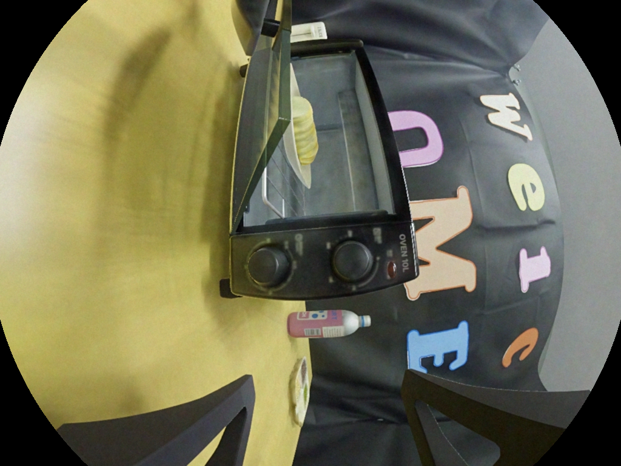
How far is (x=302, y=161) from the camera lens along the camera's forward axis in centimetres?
30.2

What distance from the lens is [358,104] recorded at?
13.13 inches

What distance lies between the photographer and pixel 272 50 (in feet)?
0.268

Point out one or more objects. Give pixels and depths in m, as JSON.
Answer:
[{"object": "white divided tray", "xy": [296, 385], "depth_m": 0.449}, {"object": "silver wire rack", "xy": [265, 198], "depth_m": 0.162}]

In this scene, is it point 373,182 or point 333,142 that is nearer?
point 373,182

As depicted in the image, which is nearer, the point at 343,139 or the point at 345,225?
the point at 345,225

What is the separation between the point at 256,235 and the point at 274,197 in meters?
0.128

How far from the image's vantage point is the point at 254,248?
0.203 m

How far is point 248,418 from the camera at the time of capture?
62mm

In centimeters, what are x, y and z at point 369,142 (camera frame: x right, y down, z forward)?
(8.8, -13.6, 30.9)

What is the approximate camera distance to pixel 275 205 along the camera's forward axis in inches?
12.57

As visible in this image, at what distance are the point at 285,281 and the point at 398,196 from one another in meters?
0.134

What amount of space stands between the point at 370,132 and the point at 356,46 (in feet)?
0.494

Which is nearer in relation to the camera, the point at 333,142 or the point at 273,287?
the point at 273,287

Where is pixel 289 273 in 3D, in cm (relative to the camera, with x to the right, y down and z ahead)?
(-1.9, 3.6, 19.4)

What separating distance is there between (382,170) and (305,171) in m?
0.128

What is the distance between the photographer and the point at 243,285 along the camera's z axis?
0.198 metres

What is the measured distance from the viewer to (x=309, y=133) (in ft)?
0.852
